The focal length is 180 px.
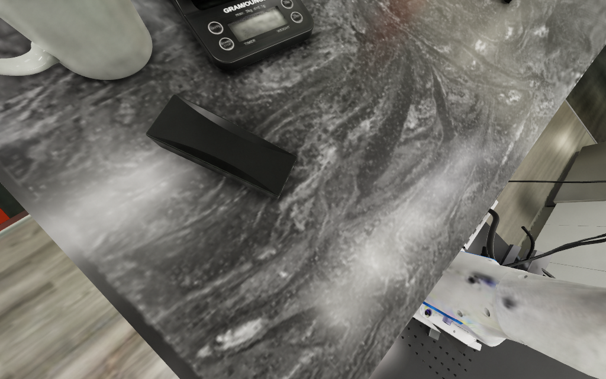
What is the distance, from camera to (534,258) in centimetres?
38.9

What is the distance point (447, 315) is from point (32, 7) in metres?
0.60

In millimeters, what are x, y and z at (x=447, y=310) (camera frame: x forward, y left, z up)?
(347, -272, -227)

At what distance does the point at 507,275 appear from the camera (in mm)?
293

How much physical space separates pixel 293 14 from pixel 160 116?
0.612 feet

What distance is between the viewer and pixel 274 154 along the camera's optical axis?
17.0 cm

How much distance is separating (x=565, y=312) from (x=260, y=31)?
19.15 inches

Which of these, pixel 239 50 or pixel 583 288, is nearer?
pixel 239 50

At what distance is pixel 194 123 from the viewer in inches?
6.20

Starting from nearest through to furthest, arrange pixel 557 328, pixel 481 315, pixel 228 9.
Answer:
1. pixel 228 9
2. pixel 557 328
3. pixel 481 315

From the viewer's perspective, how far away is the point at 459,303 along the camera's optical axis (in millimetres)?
331

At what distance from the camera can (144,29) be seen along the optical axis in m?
0.17

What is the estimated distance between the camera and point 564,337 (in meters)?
0.22

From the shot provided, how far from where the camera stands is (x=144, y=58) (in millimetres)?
176

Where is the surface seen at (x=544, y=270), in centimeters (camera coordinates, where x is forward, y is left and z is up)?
(54.0, -70.7, -23.7)

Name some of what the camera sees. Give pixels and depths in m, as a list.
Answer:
- black oblong block (257, 164): 0.165 m

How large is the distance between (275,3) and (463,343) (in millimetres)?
710

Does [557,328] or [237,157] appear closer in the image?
[237,157]
